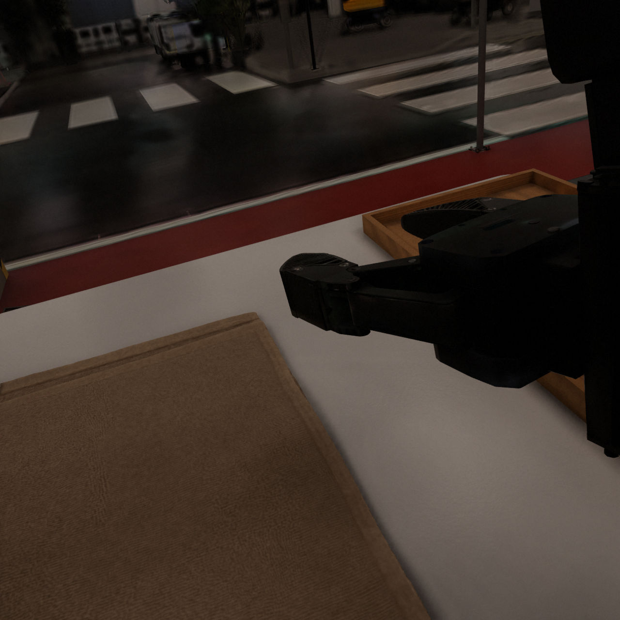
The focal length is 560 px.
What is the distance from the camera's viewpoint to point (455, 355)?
0.228m

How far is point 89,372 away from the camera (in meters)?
0.535

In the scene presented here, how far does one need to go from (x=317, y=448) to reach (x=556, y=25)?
1.030ft

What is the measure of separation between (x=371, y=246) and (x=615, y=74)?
0.538m

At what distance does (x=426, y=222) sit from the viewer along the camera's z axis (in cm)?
34.4

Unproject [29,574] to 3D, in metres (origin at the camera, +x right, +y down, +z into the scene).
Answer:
(-0.176, 0.166, 0.348)

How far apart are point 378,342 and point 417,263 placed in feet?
0.919

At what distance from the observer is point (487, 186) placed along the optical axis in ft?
2.454

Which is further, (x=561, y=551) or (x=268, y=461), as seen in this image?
(x=268, y=461)

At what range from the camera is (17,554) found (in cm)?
36.0

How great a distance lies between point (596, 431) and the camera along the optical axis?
0.201 meters

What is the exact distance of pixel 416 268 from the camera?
24.5 cm

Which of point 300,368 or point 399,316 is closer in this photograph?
point 399,316

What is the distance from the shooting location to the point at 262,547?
1.127 feet

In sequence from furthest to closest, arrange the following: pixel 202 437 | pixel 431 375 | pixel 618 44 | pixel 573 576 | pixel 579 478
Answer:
pixel 431 375 → pixel 202 437 → pixel 579 478 → pixel 573 576 → pixel 618 44

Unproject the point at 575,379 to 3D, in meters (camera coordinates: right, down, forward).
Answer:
(0.194, 0.051, 0.406)

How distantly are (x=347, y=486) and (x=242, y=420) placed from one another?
0.354ft

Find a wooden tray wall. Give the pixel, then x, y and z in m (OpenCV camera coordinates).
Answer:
(572,393), at (0.193, 0.061, 0.408)
